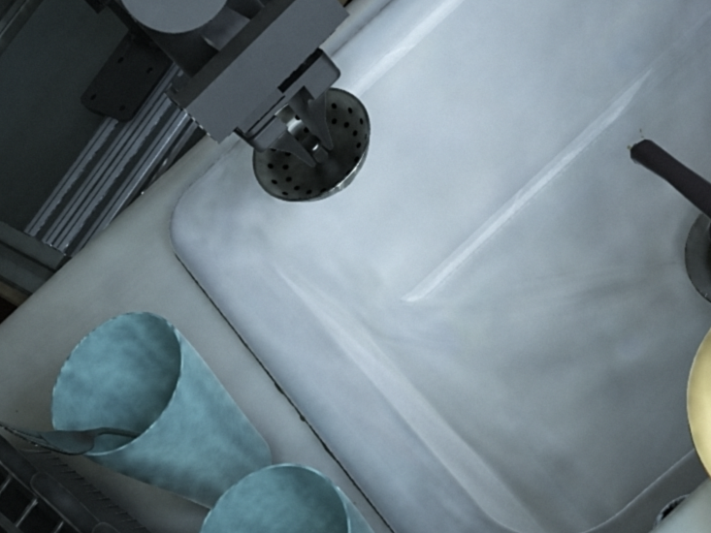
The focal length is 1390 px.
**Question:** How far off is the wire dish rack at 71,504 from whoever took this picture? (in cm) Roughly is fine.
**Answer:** 74cm from the camera.

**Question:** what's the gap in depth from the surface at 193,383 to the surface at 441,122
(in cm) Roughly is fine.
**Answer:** Approximately 26cm.

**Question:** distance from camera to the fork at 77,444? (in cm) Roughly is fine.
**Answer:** Somewhere near 77cm.

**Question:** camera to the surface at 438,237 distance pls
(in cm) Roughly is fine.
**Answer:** I'd estimate 108cm.

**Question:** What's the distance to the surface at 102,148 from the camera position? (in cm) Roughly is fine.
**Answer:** Roughly 115cm.

